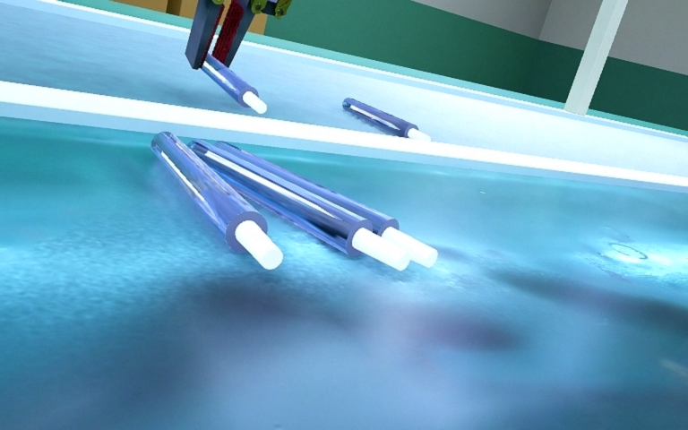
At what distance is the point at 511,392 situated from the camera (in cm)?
19.0

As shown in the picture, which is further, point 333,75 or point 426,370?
point 333,75

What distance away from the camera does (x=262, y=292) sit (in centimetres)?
21.0

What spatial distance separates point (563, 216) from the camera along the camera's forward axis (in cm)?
43.8

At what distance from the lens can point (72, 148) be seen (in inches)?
11.84

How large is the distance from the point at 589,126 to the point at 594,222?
98.8 cm

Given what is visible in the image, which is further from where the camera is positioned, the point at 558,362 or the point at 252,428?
the point at 558,362

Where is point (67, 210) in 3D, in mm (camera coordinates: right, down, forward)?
(-98, -2, 232)

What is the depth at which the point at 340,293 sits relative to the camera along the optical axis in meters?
0.225

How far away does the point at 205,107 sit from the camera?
495mm

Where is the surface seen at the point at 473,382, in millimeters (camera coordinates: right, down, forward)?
(38, 49, 190)

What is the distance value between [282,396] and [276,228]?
118 mm

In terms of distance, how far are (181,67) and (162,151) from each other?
1.224ft

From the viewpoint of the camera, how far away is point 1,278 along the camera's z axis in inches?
6.96

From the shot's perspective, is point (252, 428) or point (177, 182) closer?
point (252, 428)

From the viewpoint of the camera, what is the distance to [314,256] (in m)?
0.252

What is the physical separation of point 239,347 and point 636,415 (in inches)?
4.75

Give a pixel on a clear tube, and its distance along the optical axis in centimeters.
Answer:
[225, 217], 23.3 centimeters
